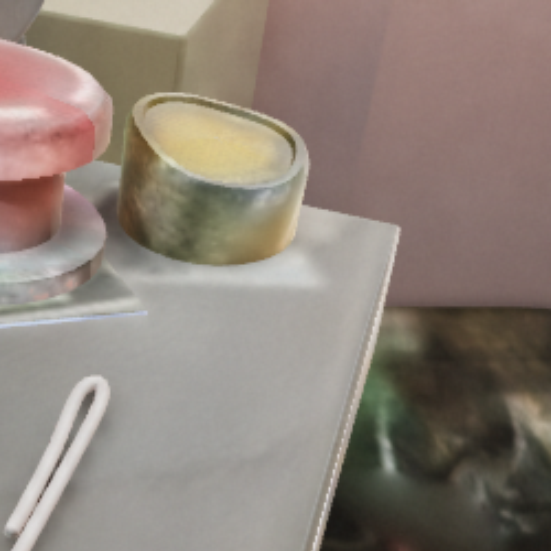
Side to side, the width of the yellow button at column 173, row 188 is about 0.03 meters.
